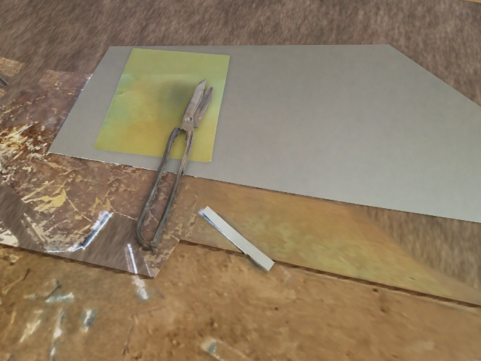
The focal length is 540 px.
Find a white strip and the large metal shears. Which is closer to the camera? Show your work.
White strip: at (220, 223), depth ≈ 111.4 cm
Large metal shears: at (200, 105), depth ≈ 133.3 cm
Depths: 111.4 < 133.3
Closer: white strip
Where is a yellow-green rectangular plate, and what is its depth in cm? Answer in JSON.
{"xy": [161, 101], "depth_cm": 134.6}
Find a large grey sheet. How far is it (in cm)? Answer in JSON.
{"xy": [295, 109], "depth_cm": 135.7}
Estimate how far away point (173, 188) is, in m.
1.152
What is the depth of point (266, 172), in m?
1.214
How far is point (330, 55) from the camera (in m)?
1.514
